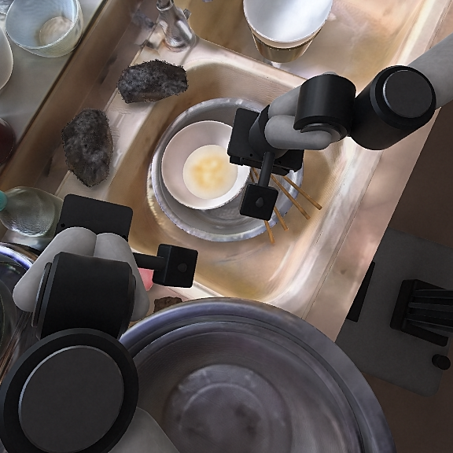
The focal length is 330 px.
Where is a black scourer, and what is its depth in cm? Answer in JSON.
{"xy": [90, 159], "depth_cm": 51.4}
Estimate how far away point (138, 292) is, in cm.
23.3
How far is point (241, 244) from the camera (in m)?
0.633
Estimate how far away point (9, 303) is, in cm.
40.9
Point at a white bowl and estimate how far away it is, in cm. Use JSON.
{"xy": [198, 177], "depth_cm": 63.2}
